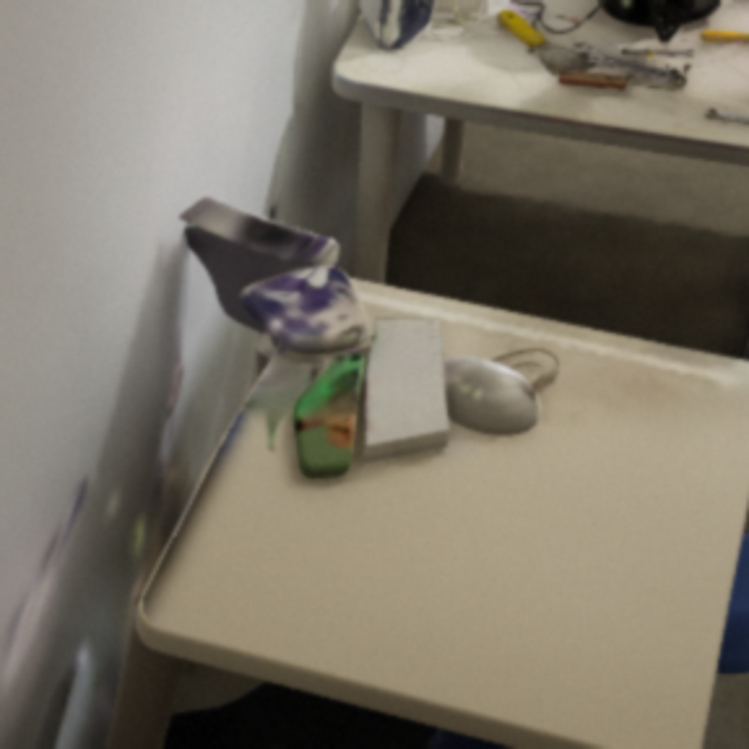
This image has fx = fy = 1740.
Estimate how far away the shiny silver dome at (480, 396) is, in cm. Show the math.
Actual span ≈ 11.5 cm
Edges: (444, 396), (537, 396)
Span in pixels = 537 − 444 = 93 px
Depth = focal length × actual span / span in pixels = 1740 × 11.5 / 93 = 215.2 cm
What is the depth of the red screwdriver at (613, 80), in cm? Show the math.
Actual span ≈ 16.9 cm
Edges: (559, 76), (670, 86)
Span in pixels = √((670 − 559)² + (86 − 76)²) = 111 px
Depth = focal length × actual span / span in pixels = 1740 × 16.9 / 111 = 264.9 cm
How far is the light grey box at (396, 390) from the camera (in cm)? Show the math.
Actual span ≈ 9.6 cm
Edges: (366, 390), (444, 390)
Span in pixels = 444 − 366 = 78 px
Depth = focal length × actual span / span in pixels = 1740 × 9.6 / 78 = 214.2 cm
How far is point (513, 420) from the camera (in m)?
2.128
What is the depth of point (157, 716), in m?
2.055
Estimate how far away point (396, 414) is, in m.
2.122
